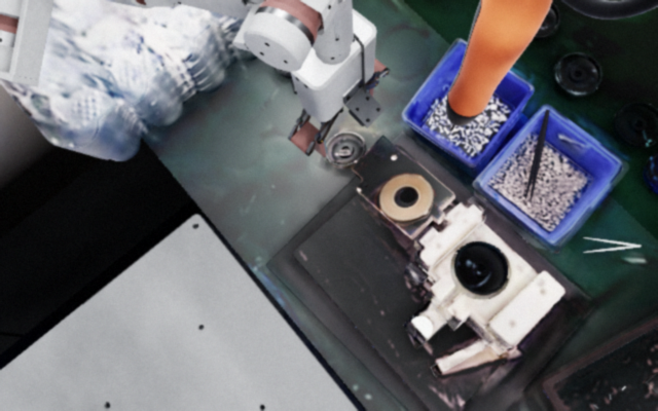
Give me the depth of the spot at (40, 83).
A: 78.6 cm
B: 146.9 cm
A: 78.6 cm
Less than 200 cm from the camera: is that where the spot at (200, 198) is?
A: No
B: Yes
B: Yes
Tell me how far into the scene the tweezers at (540, 147) sits, measured from the camera.
A: 42.9 cm
B: 77.5 cm
C: 140.2 cm
D: 253.5 cm
B: 77.5 cm
How far does the blue bin at (582, 146) lie from the point of view of this shot?
A: 151.9 cm
B: 77.1 cm
B: 77.1 cm
Work out how far the spot at (594, 147) is from the camera's viewpoint.
A: 75.7 cm
B: 114.7 cm
A: 75.7 cm
Say which is nearer to the lens: the black disc at (643, 127) or the spot at (15, 273).
A: the black disc at (643, 127)
B: the spot at (15, 273)
A: the black disc at (643, 127)
Give me the range from the camera to the spot at (294, 59).
A: 41.8 cm
B: 66.8 cm
A: 41.8 cm
At what distance from the camera does the spot at (531, 2) appear?
A: 34.5 cm
B: 75.4 cm
C: 7.2 cm
D: 15.8 cm
A: 34.5 cm
